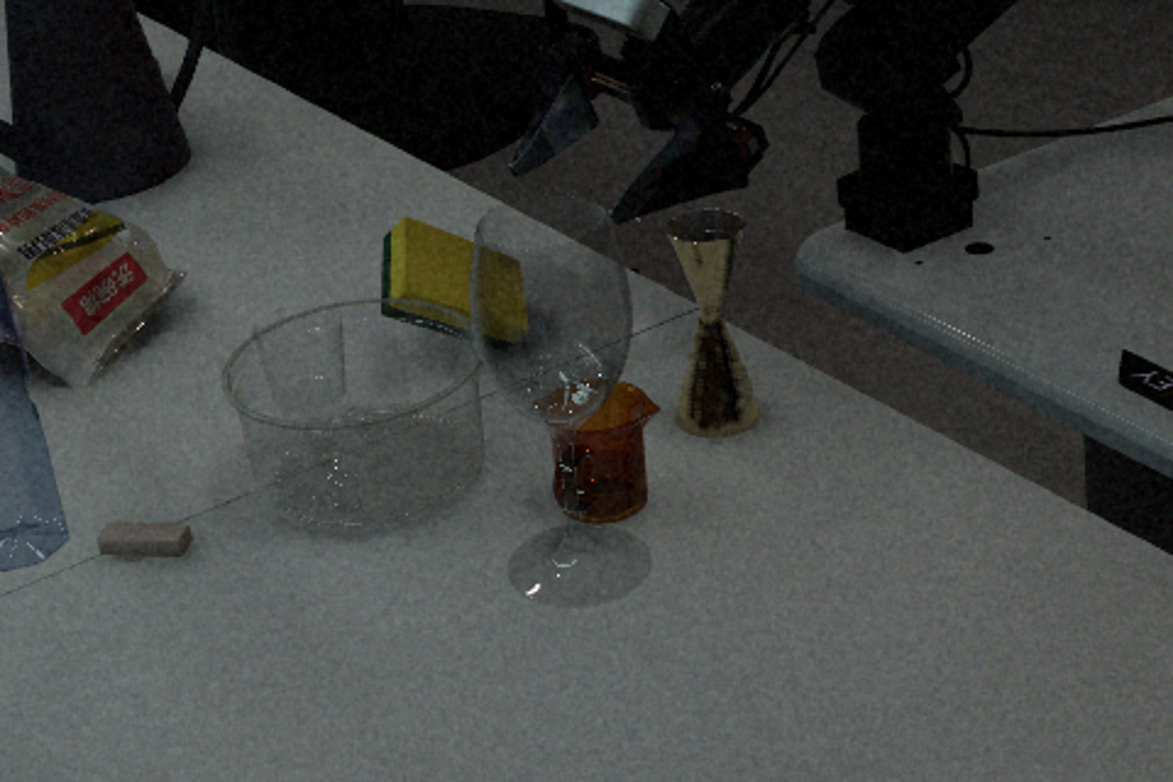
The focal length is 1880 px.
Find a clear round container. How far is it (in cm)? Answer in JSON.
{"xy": [377, 443], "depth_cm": 102.9}
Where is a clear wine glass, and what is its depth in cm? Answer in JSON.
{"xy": [521, 294], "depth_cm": 88.7}
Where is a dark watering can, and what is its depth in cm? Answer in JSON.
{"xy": [76, 130], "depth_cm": 153.6}
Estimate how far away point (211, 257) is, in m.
1.428
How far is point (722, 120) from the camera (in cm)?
109.1
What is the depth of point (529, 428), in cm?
113.7
